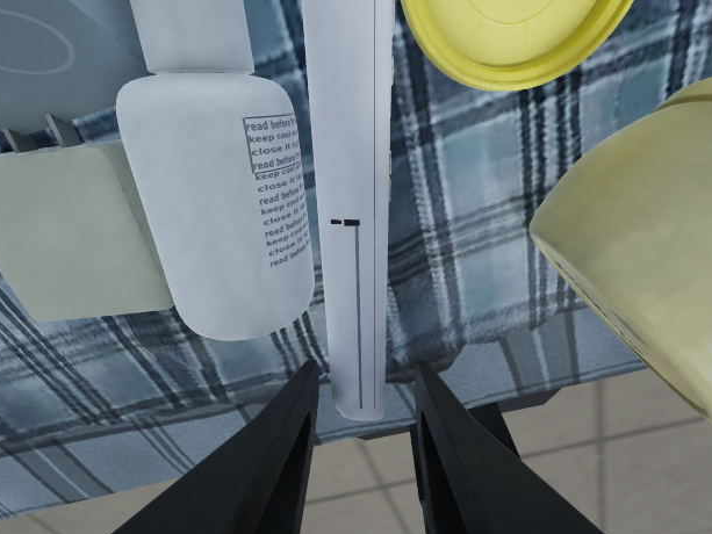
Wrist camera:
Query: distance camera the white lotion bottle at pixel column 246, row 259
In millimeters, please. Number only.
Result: 80
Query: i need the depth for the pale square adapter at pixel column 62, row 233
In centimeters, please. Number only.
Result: 9.6
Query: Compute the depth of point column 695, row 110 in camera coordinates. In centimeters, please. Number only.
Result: 6.3
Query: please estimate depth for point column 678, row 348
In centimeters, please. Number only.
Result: 5.7
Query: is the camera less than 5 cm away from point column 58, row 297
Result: no
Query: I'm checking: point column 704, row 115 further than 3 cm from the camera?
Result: yes
